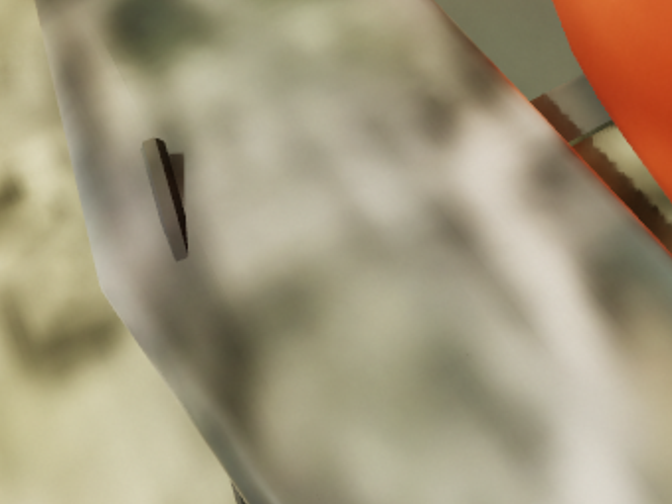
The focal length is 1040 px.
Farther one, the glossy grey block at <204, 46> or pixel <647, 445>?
The glossy grey block at <204, 46>
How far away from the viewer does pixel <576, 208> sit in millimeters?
193 mm
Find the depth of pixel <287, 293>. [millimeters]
198 mm
